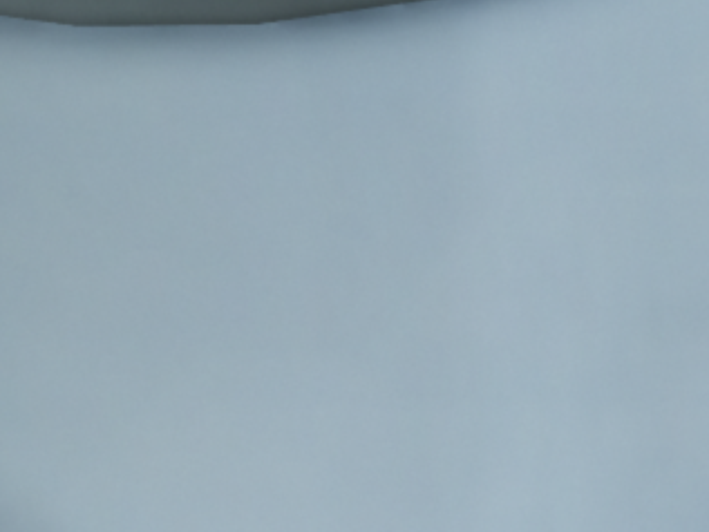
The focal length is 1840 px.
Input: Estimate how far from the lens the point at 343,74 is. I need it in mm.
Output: I'd say 66 mm.
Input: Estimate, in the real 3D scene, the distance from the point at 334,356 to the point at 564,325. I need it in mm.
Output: Roughly 8 mm in a straight line.
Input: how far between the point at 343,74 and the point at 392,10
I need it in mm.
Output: Somewhere around 3 mm.
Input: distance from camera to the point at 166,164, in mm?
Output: Roughly 67 mm from the viewpoint.
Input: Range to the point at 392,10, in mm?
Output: 65 mm or so.
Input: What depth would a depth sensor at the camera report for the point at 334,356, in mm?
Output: It's 66 mm away.
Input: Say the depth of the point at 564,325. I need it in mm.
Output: Its depth is about 65 mm.
